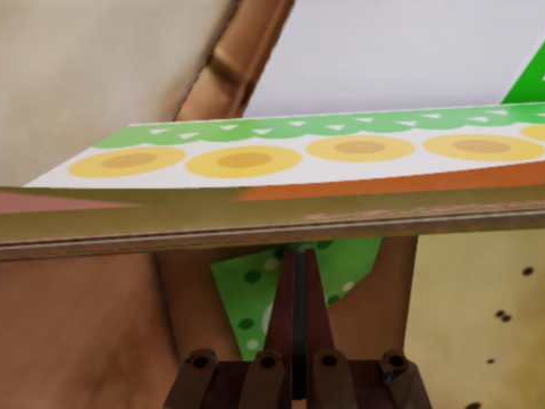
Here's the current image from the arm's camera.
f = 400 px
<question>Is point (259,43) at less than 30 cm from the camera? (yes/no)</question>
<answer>Yes.</answer>
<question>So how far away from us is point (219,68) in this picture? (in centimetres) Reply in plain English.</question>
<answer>Point (219,68) is at a depth of 23 cm.</answer>
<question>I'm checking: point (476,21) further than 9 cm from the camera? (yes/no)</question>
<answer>Yes.</answer>
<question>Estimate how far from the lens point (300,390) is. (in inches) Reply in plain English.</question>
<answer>The estimated depth of point (300,390) from the camera is 5 in.</answer>
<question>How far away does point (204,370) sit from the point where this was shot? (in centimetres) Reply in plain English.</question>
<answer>The range from the camera to point (204,370) is 11 cm.</answer>
